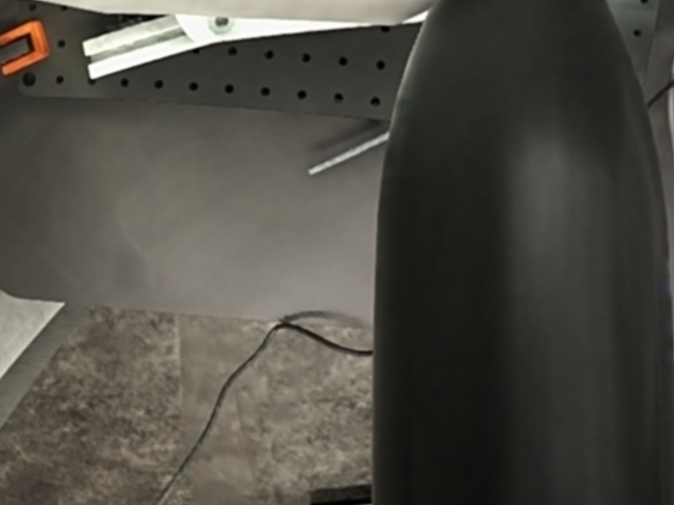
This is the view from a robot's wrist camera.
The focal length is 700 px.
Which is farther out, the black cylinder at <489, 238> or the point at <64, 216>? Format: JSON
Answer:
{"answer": "point at <64, 216>"}
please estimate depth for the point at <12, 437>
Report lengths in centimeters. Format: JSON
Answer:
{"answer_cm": 173.6}
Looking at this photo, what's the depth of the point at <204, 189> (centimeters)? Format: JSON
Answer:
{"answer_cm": 51.7}
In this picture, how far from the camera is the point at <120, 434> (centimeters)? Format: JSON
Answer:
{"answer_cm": 172.9}
